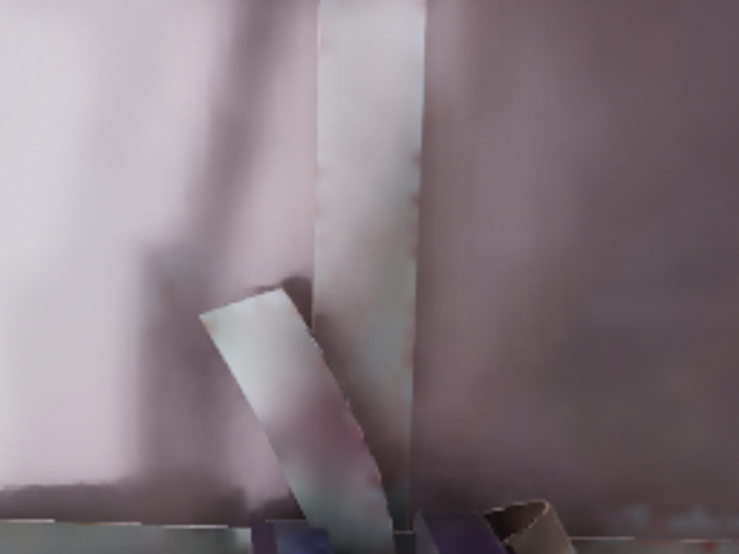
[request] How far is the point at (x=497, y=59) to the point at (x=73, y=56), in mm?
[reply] Close to 39 millimetres.
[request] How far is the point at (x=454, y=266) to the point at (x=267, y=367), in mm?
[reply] Close to 21 millimetres.
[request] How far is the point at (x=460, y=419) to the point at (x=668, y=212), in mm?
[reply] Close to 27 millimetres.
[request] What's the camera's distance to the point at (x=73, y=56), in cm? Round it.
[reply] It's 9 centimetres away.
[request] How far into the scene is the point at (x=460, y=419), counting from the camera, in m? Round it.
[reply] 0.10 metres from the camera.
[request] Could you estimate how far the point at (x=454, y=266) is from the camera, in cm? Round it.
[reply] The point at (x=454, y=266) sits about 10 centimetres away.
